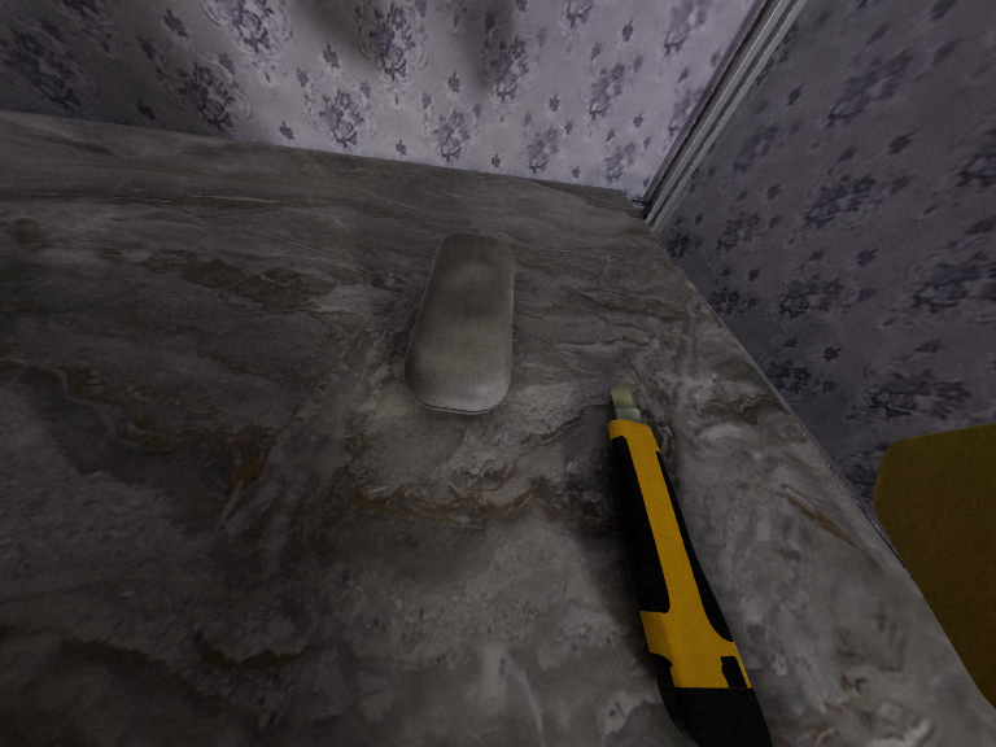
The real-world width of the grey oblong case is close to 6.0 centimeters.
The depth of the grey oblong case is 16.8 centimeters.
